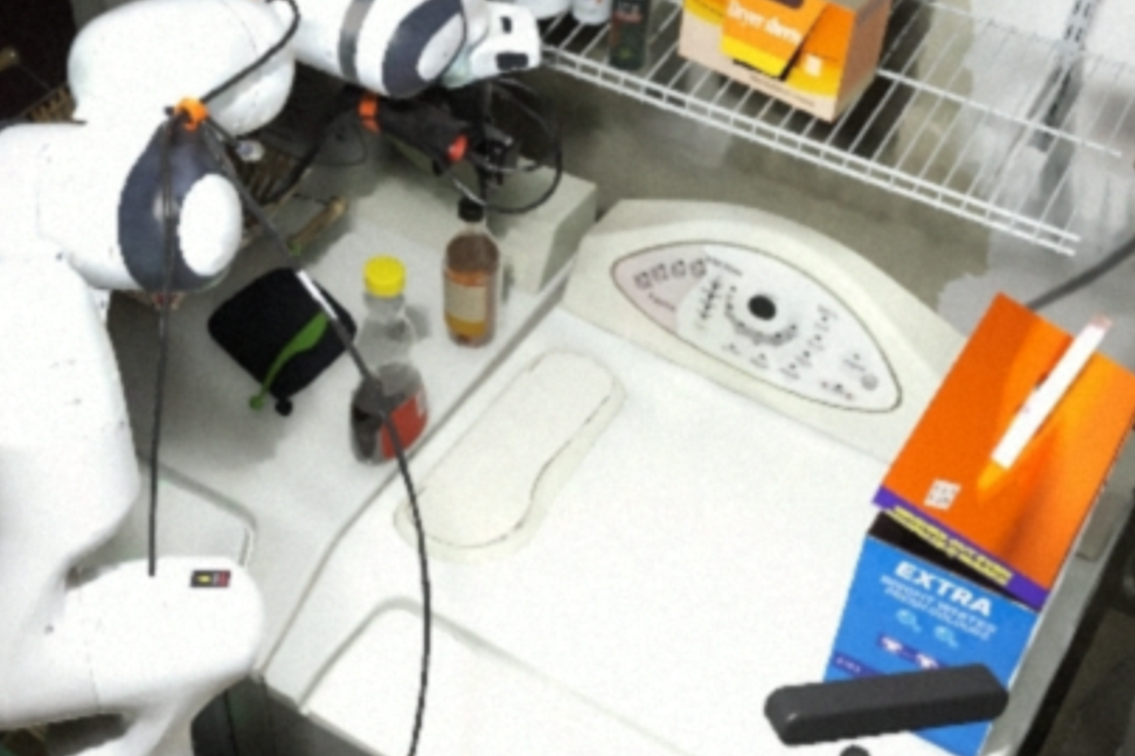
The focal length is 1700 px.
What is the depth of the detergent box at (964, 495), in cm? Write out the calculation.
Physical size ≈ 17.0 cm
Edges: (893, 463), (1076, 547)
Size in the image = √((1076 - 893)² + (547 - 463)²) = 201 px
Distance from the camera = focal length · physical size / size in the image = 1700 · 17.0 / 201 = 143.8 cm
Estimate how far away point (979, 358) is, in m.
1.542
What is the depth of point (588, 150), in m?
2.302
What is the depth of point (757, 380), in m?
1.887
